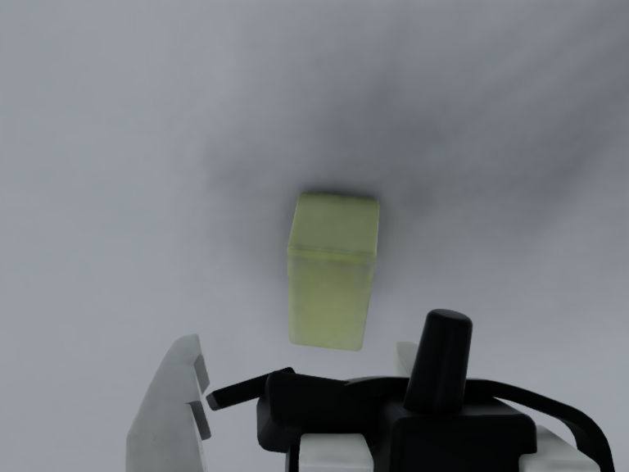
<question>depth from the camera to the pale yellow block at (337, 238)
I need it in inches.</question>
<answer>about 5.1 in</answer>
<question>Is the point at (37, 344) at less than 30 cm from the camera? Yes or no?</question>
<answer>yes</answer>
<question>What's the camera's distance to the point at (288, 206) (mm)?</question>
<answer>about 144 mm</answer>
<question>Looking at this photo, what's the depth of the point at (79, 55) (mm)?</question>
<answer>about 119 mm</answer>
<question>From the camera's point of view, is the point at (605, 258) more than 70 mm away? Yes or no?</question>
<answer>yes</answer>
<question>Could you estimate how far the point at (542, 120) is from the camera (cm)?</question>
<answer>about 11.6 cm</answer>
